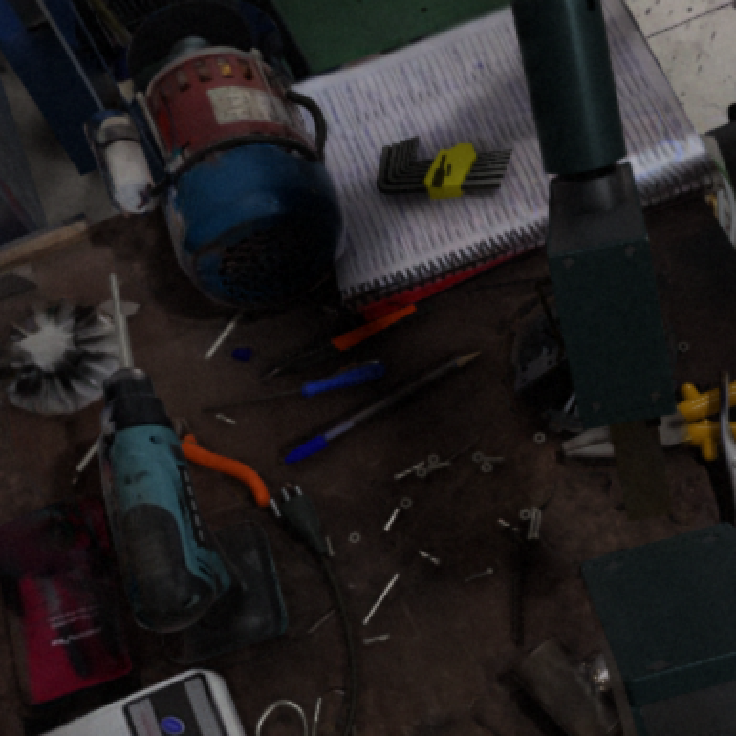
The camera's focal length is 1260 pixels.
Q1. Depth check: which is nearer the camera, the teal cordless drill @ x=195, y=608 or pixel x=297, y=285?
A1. the teal cordless drill @ x=195, y=608

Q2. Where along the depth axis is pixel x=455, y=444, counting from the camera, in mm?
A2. approximately 859 mm

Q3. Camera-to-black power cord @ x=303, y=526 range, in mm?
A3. approximately 835 mm

